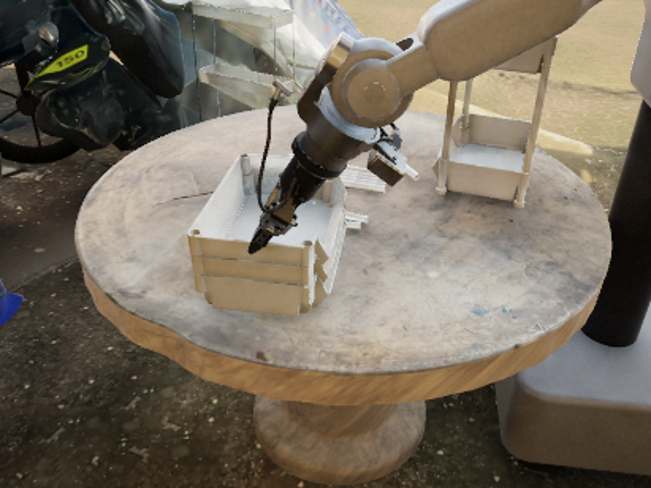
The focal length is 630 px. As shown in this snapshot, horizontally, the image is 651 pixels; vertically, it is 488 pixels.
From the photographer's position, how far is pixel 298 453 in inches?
55.57

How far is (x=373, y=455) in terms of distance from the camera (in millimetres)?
1407

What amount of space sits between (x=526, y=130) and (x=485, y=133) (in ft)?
0.29

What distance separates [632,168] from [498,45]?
0.72m

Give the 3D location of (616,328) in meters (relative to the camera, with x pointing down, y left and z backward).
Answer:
(0.184, -0.633, -1.358)

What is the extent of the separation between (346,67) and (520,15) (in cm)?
17.7

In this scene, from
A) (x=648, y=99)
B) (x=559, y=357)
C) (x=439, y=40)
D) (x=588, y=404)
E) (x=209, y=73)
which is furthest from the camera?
(x=209, y=73)

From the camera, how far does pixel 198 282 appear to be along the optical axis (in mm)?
892

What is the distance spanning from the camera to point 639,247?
124.7 centimetres

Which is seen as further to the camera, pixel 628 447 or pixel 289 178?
pixel 628 447

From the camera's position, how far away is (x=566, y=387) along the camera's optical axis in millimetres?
1281

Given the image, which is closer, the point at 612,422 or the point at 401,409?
the point at 612,422

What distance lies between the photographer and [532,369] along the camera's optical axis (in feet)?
4.34

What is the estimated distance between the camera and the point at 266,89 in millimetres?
2186

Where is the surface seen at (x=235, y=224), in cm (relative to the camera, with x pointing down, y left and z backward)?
(-3.2, 14.4, -101.1)

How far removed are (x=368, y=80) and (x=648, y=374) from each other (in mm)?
1030

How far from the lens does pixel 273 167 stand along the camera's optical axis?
3.532 feet
